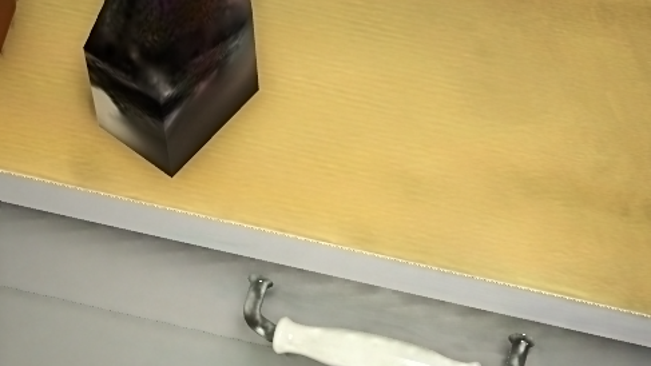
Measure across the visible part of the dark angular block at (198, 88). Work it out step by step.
Actual size ≈ 8.0 cm
Edges: (90, 88), (258, 88)
Apparent size = 258 − 90 = 168 px
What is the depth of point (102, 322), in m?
1.216
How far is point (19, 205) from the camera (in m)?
1.072
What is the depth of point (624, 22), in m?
1.089
